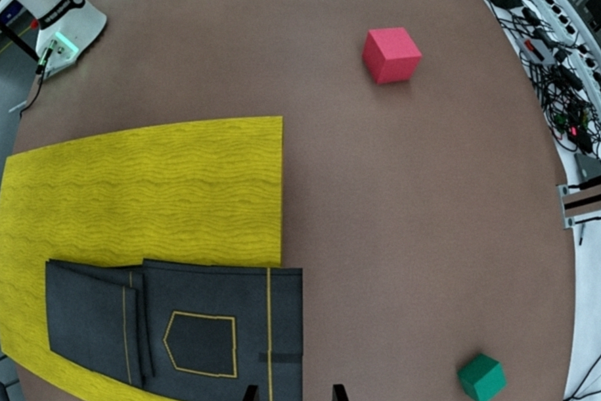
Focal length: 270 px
Do we move right or left to line up with the denim trousers at x=236, y=340?
left

How far does the hand have to reach forward to get level with the pink cube at x=393, y=58, in cm?
13.1

Distance from the jaw tips to the denim trousers at x=236, y=340 along the approach axis, in cm?
9.0

Hey, is point x=335, y=269 within 10 centimeters of your fingertips right now? Reply YES or NO.
NO

